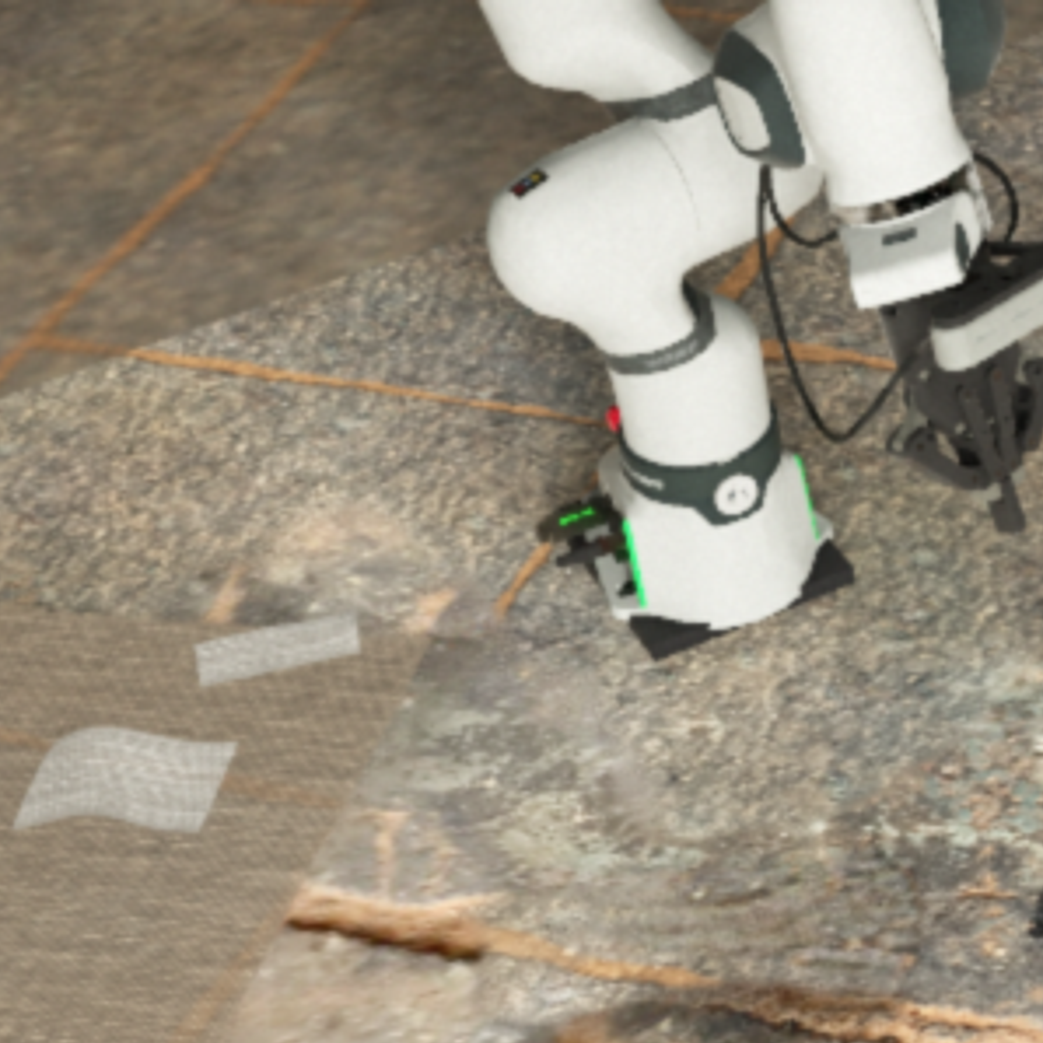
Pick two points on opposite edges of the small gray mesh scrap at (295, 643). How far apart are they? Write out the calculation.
True size ≈ 12.6 cm
Endpoints: (196, 665), (356, 631)
Apparent size = sqrt((356 - 196)^2 + (665 - 631)^2) = 164 px
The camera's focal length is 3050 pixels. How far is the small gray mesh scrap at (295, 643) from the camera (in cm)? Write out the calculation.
Depth = focal length * true size / apparent size = 3050 * 12.6 / 164 = 234.3 cm
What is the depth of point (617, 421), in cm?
230.1
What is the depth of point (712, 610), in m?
2.299
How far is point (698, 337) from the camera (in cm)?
215.4
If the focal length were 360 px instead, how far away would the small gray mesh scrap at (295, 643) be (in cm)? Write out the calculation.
Depth = focal length * true size / apparent size = 360 * 12.6 / 164 = 27.7 cm
